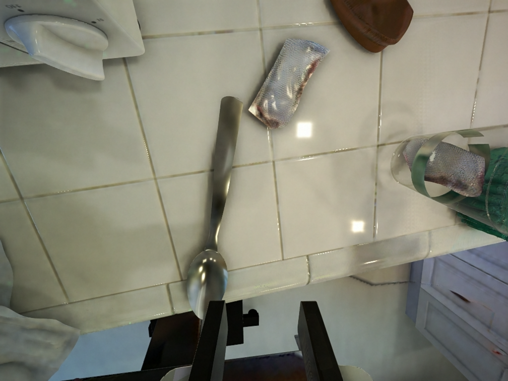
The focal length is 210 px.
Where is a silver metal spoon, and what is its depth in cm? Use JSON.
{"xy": [212, 278], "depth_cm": 22.4}
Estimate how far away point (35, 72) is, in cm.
16.0
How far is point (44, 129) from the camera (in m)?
0.171
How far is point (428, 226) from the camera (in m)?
0.258
